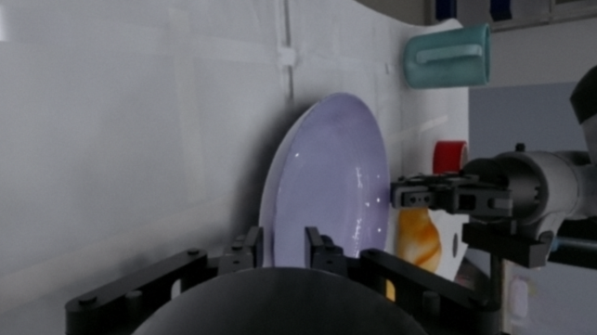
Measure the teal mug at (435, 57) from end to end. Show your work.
True size ≈ 12.2 cm
Edge pixels: (402, 60), (490, 54)
Size in pixels = √((490 - 402)² + (60 - 54)²) = 88 px
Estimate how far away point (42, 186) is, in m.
0.13
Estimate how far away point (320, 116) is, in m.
0.28
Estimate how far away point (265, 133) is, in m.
0.24
